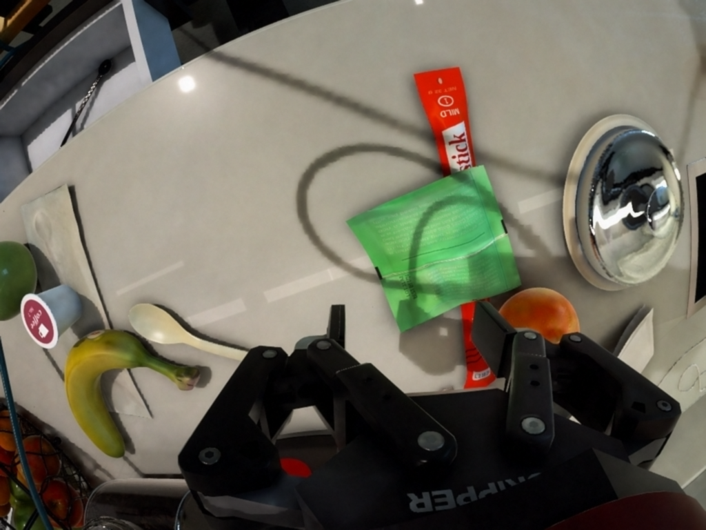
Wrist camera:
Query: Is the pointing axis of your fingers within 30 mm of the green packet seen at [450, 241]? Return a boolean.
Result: False
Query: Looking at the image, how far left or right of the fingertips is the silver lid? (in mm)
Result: right by 200
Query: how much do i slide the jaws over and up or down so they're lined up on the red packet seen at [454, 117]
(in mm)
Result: right by 40, then up by 108
